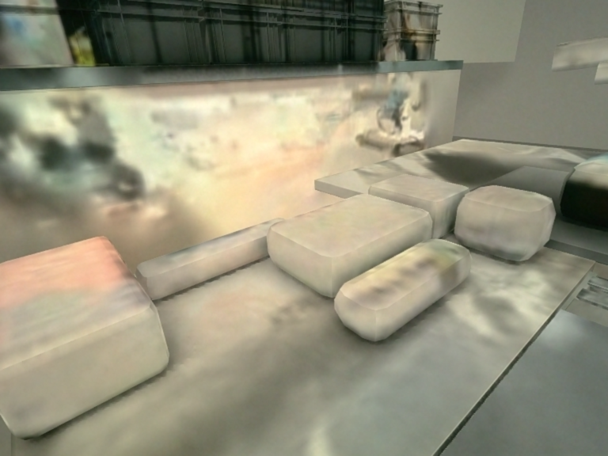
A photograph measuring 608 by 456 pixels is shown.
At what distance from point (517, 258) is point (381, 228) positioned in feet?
0.278

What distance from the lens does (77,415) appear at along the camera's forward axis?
0.121 metres

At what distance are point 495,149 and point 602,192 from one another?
314 mm

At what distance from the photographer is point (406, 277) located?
157 mm

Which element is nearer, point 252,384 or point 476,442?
point 476,442

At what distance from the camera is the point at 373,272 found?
0.532 ft

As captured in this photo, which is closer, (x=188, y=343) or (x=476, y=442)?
(x=476, y=442)

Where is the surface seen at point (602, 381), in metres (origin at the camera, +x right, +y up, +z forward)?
(0.111, -0.057, 0.126)

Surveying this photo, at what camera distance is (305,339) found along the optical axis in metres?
0.154

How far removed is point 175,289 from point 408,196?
164 mm

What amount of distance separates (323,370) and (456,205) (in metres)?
0.159

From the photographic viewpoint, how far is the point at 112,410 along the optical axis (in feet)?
0.410

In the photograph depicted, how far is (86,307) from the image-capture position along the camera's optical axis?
0.418ft

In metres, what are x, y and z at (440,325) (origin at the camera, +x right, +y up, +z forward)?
(0.064, -0.046, 0.158)

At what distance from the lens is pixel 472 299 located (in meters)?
0.175

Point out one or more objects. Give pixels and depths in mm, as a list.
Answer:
- rounded block (72, 302): 131 mm
- cream elongated block (421, 275): 159 mm

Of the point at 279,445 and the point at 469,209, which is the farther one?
the point at 469,209

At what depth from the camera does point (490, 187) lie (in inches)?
8.72
